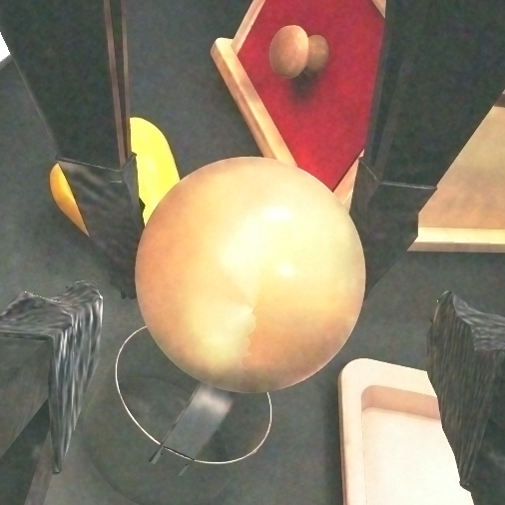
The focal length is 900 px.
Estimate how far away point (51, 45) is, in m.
0.152
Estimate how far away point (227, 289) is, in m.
0.142
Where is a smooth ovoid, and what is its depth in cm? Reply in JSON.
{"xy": [252, 232], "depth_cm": 14.3}
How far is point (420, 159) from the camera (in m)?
0.163
